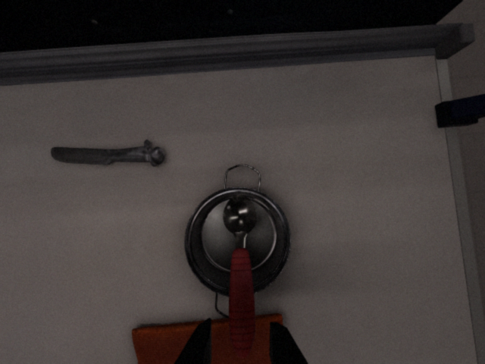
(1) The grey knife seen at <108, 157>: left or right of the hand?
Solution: I'd say left.
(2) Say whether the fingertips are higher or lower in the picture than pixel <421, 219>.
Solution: The fingertips are lower in the picture.
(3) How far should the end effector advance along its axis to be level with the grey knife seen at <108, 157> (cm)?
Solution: 7.8 cm in the pointing direction.
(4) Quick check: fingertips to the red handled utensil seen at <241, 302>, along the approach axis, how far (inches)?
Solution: That'd be 1.3 in.
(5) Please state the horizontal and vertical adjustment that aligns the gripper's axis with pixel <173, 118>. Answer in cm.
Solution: It's 7.7 cm to the left and 17.5 cm up in the gripper's frame.
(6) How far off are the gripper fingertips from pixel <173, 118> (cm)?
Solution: My estimate: 20.9 cm.
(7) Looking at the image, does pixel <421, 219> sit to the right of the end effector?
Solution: Yes.
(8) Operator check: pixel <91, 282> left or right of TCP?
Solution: Left, I think.
